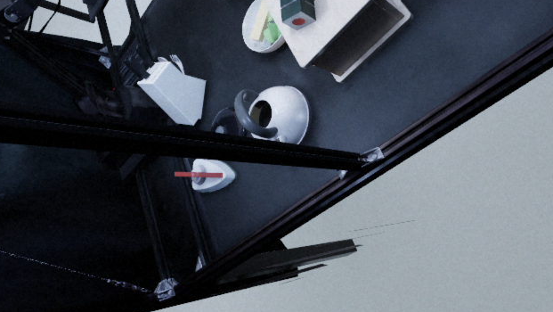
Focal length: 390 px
distance from the dark green block at [300, 15] to the white kettle at [273, 115]: 0.177 m
the white kettle at [273, 115] depth: 0.662 m
depth to the white knife holder at [174, 100]: 0.844 m
Euclidean the white red toy at [207, 181]–the white knife holder at [174, 100]: 0.188 m
nearest to cam (the dark green block at [300, 15]|the white red toy at [207, 181]): the dark green block
the spot at [106, 106] camera distance: 0.910 m
